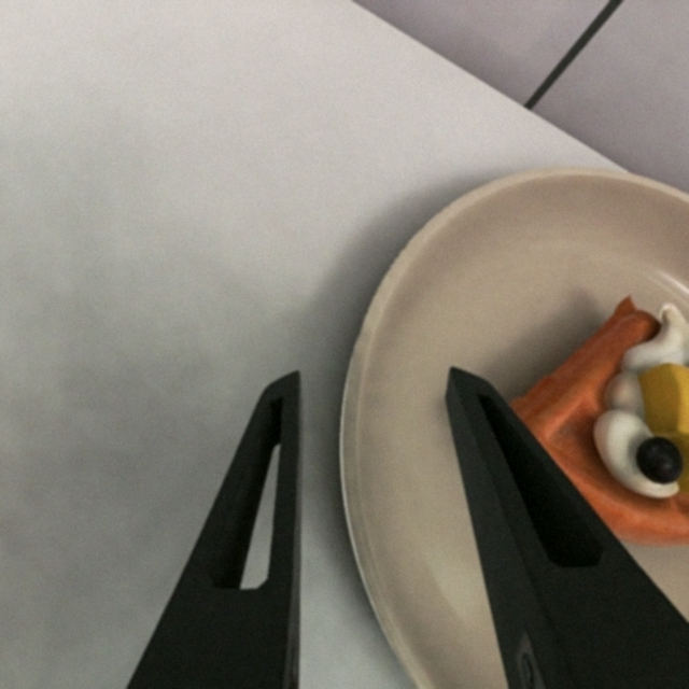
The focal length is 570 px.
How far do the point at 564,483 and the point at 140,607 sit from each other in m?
0.130

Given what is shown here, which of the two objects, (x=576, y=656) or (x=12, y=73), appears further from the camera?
(x=12, y=73)

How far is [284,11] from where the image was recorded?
0.237 metres

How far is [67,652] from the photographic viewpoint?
0.507 feet

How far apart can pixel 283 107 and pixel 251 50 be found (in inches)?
1.10

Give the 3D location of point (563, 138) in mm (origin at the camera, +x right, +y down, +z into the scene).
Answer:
(100, -94, 258)

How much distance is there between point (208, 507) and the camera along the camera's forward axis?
0.174m

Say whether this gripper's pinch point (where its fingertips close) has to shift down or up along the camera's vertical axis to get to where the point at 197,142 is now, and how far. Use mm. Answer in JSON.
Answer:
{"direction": "up", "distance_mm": 84}

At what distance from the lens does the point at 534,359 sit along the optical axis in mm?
214

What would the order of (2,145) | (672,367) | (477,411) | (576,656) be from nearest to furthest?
1. (576,656)
2. (477,411)
3. (672,367)
4. (2,145)

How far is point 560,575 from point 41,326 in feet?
0.538

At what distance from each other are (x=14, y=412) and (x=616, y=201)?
0.732ft

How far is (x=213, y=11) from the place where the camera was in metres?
0.227

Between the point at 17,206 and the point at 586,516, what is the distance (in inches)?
7.42

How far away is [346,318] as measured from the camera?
0.204m

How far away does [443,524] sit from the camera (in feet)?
0.611

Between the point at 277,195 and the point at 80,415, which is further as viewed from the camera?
the point at 277,195

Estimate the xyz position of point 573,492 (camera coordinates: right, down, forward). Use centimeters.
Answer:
(3.5, 2.2, 8.6)

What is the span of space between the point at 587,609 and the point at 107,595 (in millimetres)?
139

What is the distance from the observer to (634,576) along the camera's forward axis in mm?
72

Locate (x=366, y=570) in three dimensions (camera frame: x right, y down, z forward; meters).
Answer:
(0.006, 0.058, 0.146)

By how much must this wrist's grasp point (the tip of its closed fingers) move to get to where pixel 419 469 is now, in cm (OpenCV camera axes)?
(1.8, 3.2, 6.7)

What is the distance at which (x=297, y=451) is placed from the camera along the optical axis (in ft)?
0.319

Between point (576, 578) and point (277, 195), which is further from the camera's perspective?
point (277, 195)

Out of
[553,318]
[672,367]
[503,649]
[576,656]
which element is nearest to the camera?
[576,656]

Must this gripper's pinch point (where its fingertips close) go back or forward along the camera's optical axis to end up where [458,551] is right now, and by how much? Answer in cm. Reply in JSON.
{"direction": "forward", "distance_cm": 6.2}

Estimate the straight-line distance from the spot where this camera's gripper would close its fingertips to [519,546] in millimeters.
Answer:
52
